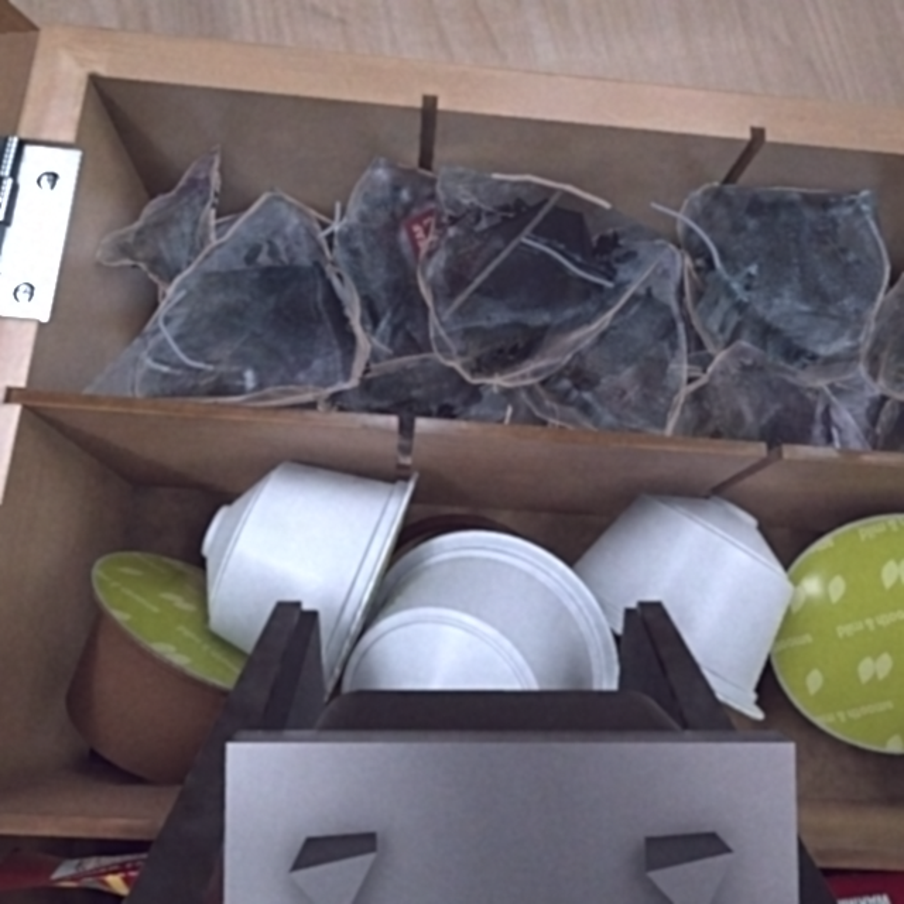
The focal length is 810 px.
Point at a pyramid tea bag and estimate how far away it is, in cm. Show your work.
Location: (503, 293)
Edges: (511, 385), (561, 183)
Span in pixels = √((561 − 511)² + (385 − 183)²) = 208 px
Real span ≈ 4.4 cm
Depth = focal length × real span / span in pixels = 810 × 4.4 / 208 = 17.1 cm
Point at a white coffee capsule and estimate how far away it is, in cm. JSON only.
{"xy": [274, 543], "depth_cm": 15.0}
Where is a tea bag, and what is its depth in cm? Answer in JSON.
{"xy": [793, 240], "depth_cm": 17.8}
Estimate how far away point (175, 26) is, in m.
0.25
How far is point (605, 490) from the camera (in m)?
0.18
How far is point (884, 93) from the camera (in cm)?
26.7
